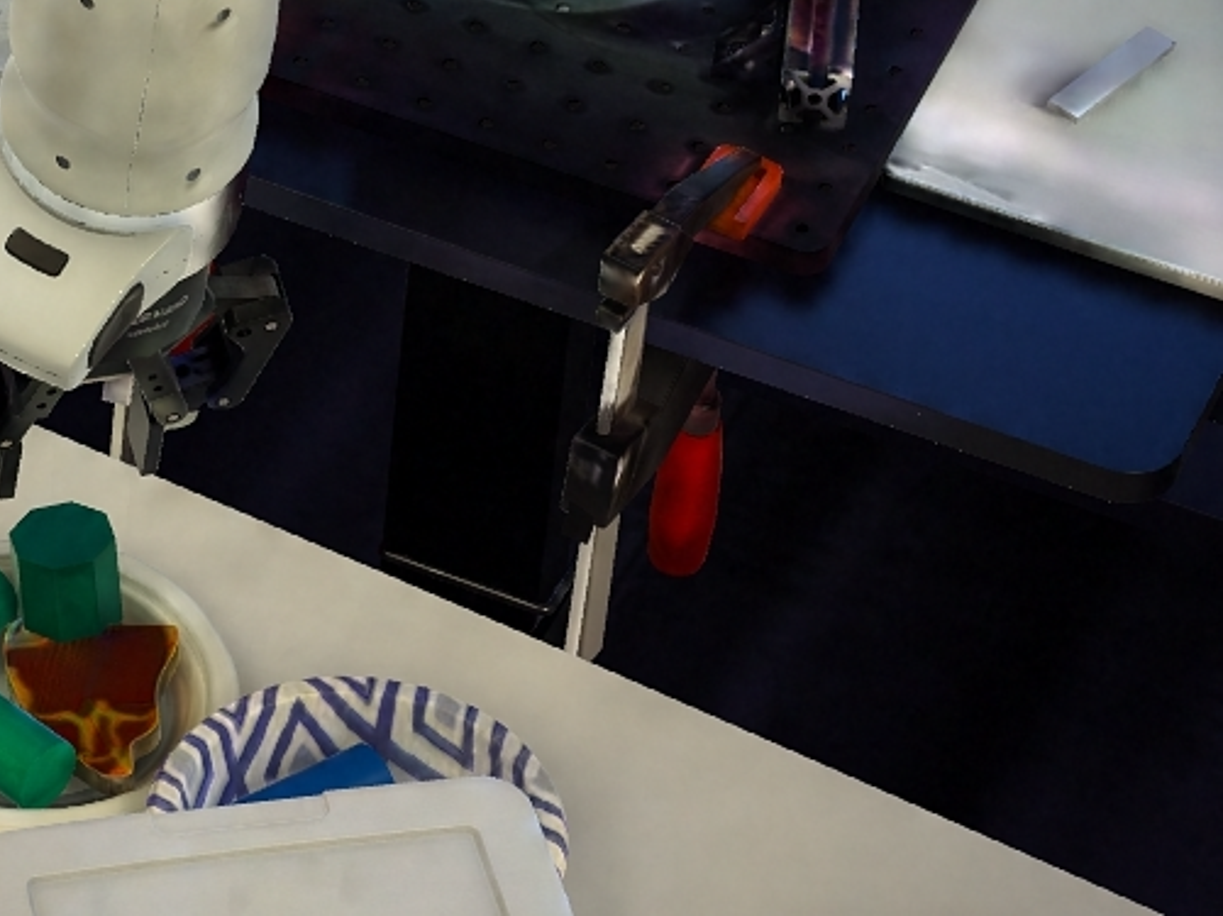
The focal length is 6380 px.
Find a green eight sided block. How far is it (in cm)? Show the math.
Pixel: (59, 548)
Opposite edges: (58, 503), (73, 639)
Apparent size = √((73 - 58)² + (639 - 503)²) = 137 px
Real size ≈ 5.2 cm
Distance = focal length × real size / apparent size = 6380 × 5.2 / 137 = 242.2 cm
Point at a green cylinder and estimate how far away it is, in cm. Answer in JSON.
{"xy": [35, 770], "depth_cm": 230.9}
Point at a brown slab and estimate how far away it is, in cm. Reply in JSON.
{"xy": [120, 712], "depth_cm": 234.5}
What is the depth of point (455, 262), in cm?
236.3
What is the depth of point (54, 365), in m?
2.117
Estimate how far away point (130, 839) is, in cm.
215.1
